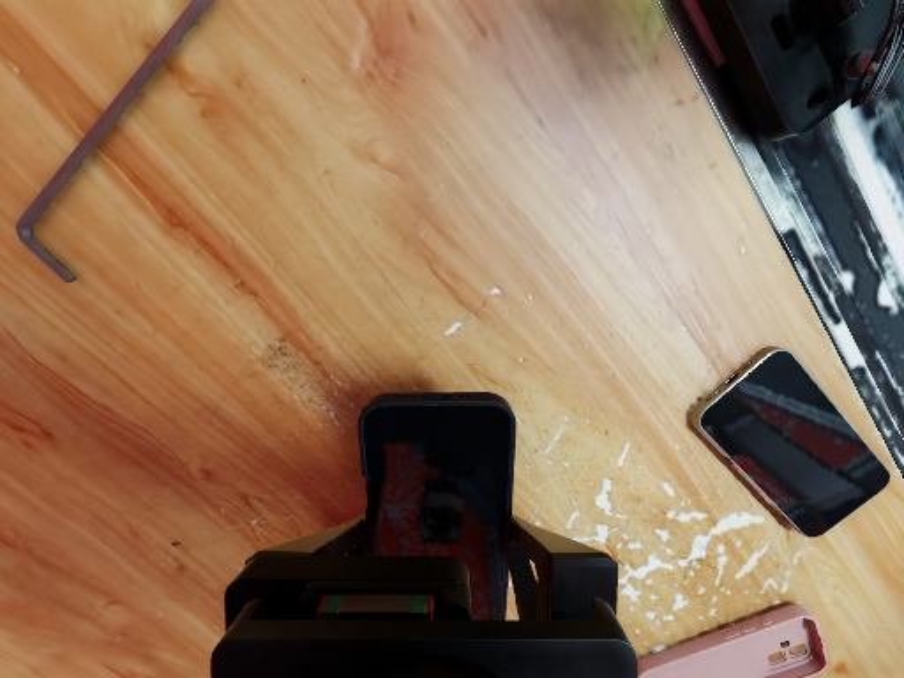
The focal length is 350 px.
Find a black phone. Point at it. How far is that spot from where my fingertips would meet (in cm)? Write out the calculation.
Where the fingertips would meet: at (439, 528), depth: about 18.4 cm
Black phone: at (806, 484), depth: about 24.0 cm
Ahead = object depth - fingertip depth = 24.0 - 18.4 = 5.6 cm
Right of the fingertips: about 25.1 cm
Down from the fingertips: about 0.0 cm
Distance = sqrt(ahead^2 + right^2 + down^2) = sqrt(5.6^2 + 25.1^2 + 0.0^2) = 25.7 cm
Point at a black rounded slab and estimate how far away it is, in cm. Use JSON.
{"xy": [507, 406], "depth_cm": 16.0}
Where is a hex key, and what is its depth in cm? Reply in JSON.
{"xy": [122, 99], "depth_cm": 16.7}
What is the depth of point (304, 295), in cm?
20.2
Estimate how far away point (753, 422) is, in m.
0.227
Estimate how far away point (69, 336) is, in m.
0.202
